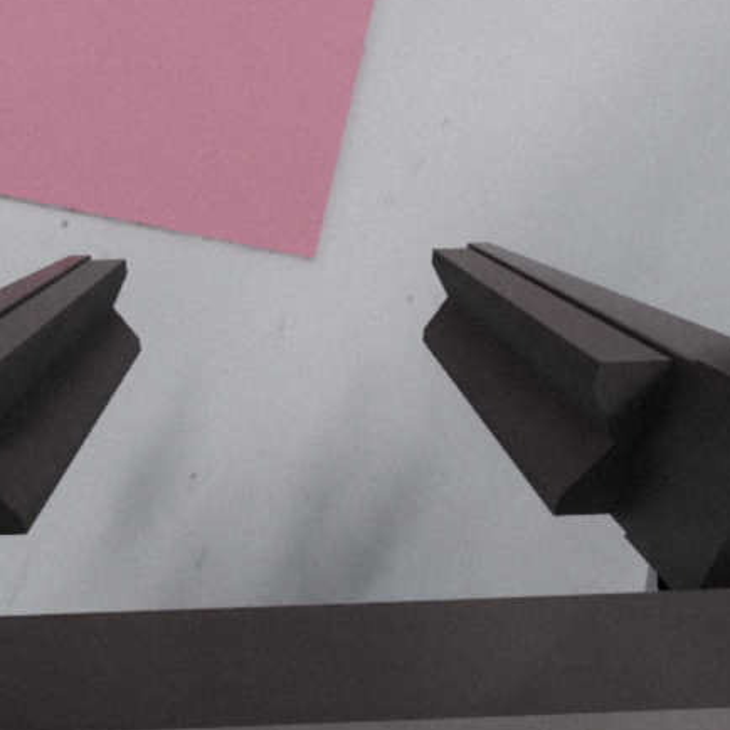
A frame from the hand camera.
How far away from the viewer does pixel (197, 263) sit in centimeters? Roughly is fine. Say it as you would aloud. Twenty-one centimetres
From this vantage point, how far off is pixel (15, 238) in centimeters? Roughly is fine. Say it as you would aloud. Twenty centimetres
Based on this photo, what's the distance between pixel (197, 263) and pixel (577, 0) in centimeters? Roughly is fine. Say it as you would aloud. Twenty-one centimetres
